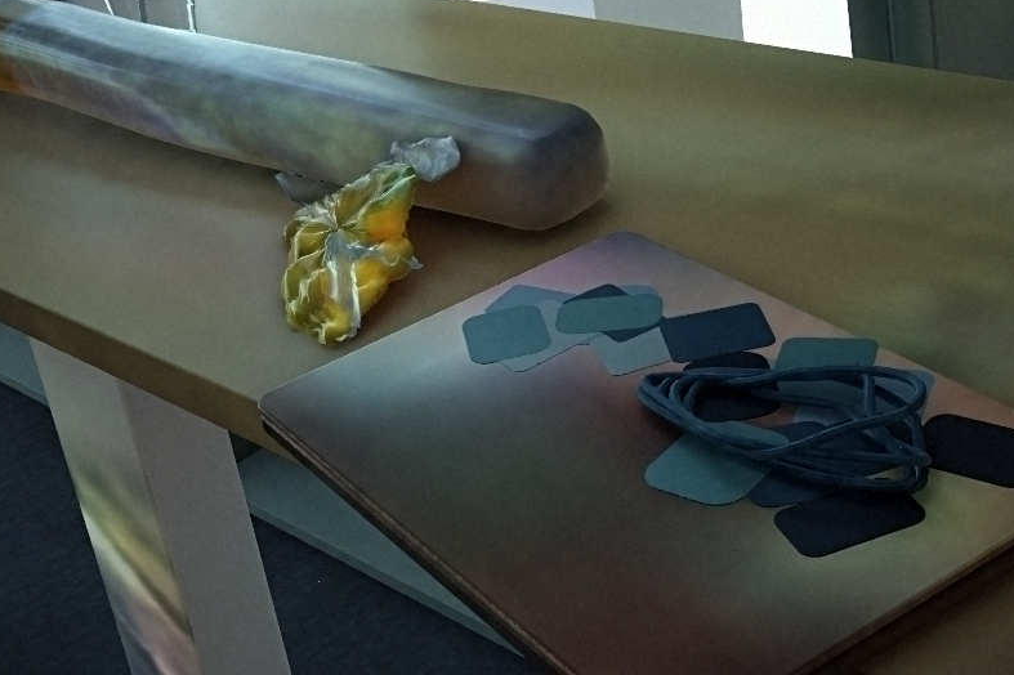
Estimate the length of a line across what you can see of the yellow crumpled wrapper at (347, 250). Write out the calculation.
Physical size: about 9.7 cm
Opposite edges: (287, 311), (417, 181)
Size in the image = sqrt((417 - 287)^2 + (311 - 181)^2) = 184 px
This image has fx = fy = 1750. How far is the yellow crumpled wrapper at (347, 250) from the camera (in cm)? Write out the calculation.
Distance from the camera = focal length * physical size / size in the image = 1750 * 9.7 / 184 = 92.3 cm
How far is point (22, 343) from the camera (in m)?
2.623
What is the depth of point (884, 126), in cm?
98.1
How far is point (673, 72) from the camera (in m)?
1.116
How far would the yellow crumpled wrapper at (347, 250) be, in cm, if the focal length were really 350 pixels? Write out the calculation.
Distance from the camera = focal length * physical size / size in the image = 350 * 9.7 / 184 = 18.5 cm
